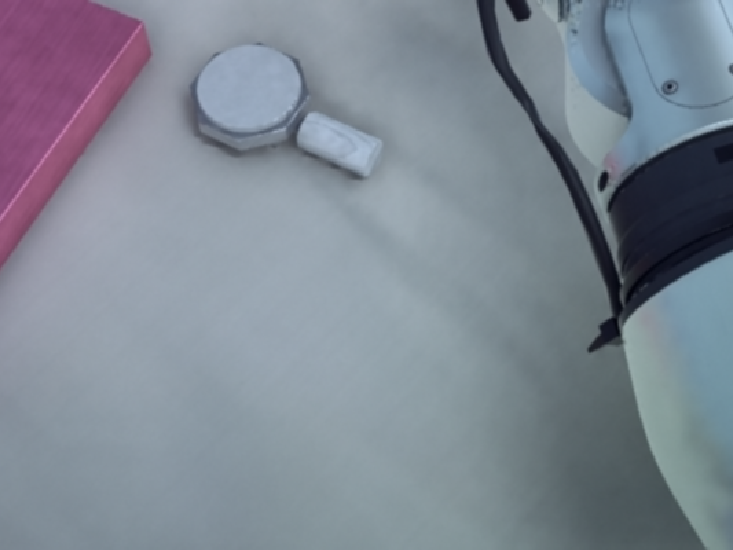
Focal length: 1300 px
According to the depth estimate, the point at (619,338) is 36.2 centimeters from the camera.
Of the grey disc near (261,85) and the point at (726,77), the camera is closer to the point at (726,77).
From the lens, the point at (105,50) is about 50.4 centimeters away.
